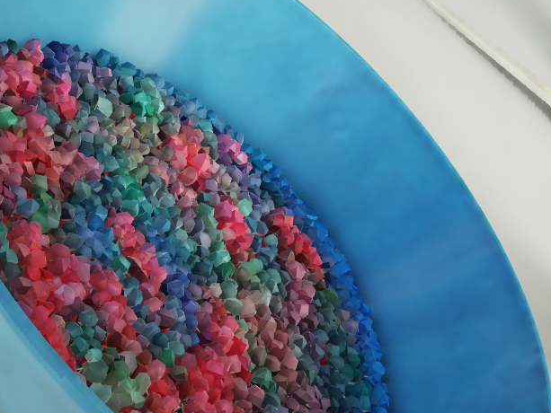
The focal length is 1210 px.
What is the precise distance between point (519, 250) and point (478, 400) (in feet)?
0.683

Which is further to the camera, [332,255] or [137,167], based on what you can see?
[332,255]

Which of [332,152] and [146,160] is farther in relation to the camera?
[332,152]

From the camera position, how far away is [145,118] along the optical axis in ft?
1.015

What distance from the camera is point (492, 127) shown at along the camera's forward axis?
0.558 metres

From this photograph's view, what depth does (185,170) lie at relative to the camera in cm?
30.7

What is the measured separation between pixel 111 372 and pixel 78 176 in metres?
0.052

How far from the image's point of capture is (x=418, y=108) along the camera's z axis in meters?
0.514

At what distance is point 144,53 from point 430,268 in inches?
3.76

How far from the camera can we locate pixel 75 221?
266 mm

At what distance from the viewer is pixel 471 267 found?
321 mm

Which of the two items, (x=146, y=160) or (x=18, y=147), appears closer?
(x=18, y=147)

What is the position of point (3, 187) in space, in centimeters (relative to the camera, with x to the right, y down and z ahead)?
(-5.8, -0.4, 25.7)

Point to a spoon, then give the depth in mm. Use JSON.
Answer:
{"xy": [533, 86], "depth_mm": 611}

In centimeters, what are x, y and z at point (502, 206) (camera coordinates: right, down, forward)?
(9.6, 0.0, 51.1)

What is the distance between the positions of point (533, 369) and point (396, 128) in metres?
0.079

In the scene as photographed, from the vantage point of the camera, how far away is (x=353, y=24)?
0.521 meters

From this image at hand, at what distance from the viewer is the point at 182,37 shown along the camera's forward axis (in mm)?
324
